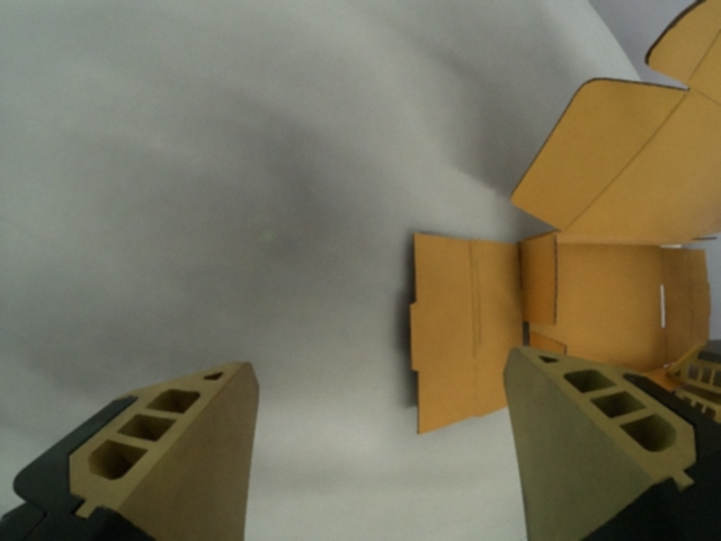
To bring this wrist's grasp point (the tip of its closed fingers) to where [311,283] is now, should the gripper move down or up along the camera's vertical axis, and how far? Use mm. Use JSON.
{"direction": "up", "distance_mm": 24}

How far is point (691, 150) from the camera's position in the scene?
0.088 meters

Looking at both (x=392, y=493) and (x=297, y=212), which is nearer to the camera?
(x=297, y=212)

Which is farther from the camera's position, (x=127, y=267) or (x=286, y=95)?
(x=286, y=95)

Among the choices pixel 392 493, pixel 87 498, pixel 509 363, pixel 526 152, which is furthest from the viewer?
pixel 526 152

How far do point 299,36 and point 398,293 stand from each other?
0.432 feet

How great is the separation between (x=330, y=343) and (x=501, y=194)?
0.439ft

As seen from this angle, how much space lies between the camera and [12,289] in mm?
82

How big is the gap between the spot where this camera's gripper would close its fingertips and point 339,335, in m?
0.053

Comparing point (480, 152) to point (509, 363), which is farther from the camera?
point (480, 152)

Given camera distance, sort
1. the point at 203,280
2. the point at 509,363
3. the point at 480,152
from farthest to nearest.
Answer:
the point at 480,152, the point at 203,280, the point at 509,363

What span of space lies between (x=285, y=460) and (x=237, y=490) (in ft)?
0.227

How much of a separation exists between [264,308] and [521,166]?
0.181m

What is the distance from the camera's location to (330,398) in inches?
5.64

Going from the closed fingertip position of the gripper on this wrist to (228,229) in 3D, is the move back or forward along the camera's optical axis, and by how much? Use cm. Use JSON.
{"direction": "forward", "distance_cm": 2.9}

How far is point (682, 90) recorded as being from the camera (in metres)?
0.065

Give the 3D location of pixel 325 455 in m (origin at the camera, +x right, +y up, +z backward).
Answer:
(-0.017, -0.086, -0.142)

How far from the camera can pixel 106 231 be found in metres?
0.101

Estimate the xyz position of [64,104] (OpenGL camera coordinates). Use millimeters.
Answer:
(-119, 67, -88)

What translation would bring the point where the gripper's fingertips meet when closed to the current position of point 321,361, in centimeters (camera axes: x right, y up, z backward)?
(-2.2, -1.0, -4.7)

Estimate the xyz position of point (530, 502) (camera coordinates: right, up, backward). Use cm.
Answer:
(4.4, -6.1, -6.7)

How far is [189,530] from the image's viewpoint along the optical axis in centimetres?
4.7

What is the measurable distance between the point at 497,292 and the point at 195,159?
164mm

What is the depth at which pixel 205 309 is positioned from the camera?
0.120m

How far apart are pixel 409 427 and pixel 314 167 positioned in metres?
0.135

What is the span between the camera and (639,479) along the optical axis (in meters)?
0.033

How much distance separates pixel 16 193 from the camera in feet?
0.266
